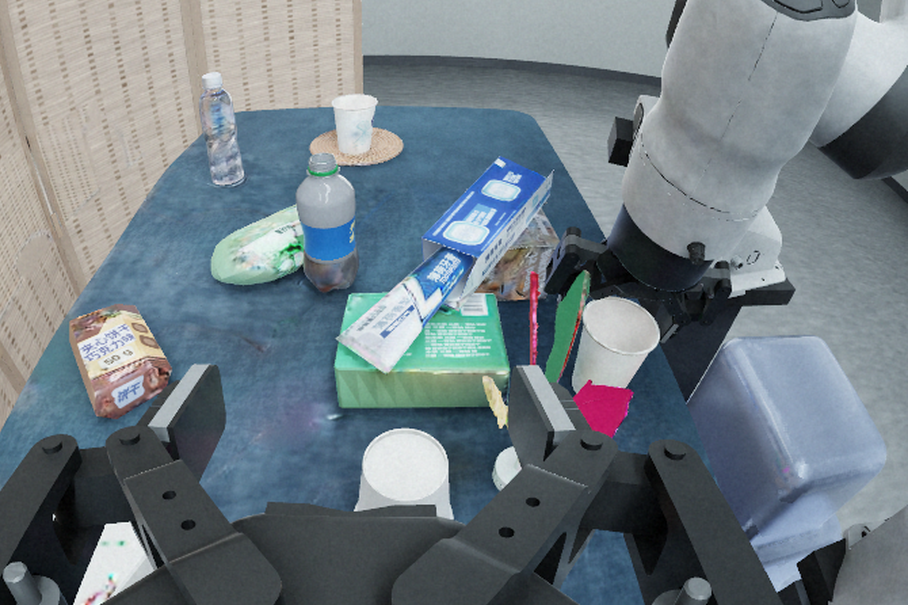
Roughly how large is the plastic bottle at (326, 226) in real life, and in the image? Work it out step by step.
True span ≈ 14.7 cm
Edges: (322, 153), (331, 290)
Span in the image = √((331 - 322)² + (290 - 153)²) = 137 px
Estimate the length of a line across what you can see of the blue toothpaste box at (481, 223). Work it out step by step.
True span ≈ 7.0 cm
Edges: (455, 202), (509, 246)
Span in the image = √((509 - 455)² + (246 - 202)²) = 70 px
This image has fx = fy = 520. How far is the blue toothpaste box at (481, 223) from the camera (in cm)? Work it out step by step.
Distance from the camera = focal length × true span / span in the image = 520 × 7.0 / 70 = 52.0 cm
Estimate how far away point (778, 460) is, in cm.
39.6
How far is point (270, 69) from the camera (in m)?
1.218
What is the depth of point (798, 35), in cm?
14.6
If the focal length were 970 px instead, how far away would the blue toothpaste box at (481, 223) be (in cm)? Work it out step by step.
Distance from the camera = focal length × true span / span in the image = 970 × 7.0 / 70 = 97.0 cm
